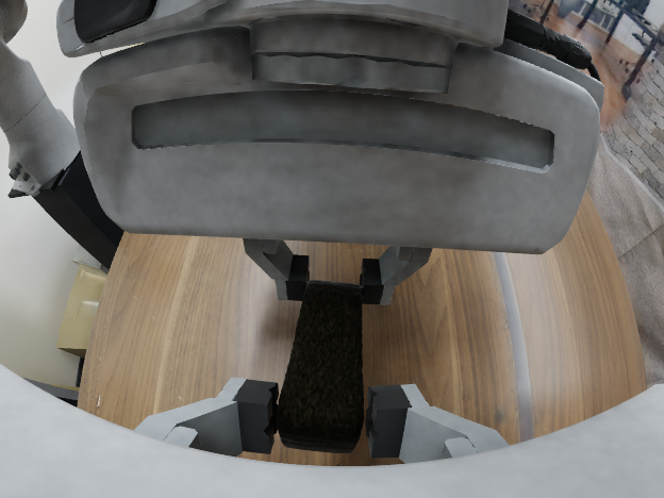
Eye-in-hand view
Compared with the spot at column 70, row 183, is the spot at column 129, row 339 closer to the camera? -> yes
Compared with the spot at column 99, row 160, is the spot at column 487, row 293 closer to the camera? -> no
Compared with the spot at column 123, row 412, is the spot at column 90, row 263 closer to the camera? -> no
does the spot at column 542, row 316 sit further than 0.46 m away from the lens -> no
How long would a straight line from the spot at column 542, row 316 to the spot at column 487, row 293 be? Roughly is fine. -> I'd say 0.08 m.
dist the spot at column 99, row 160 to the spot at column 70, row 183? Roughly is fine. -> Somewhere around 0.53 m.
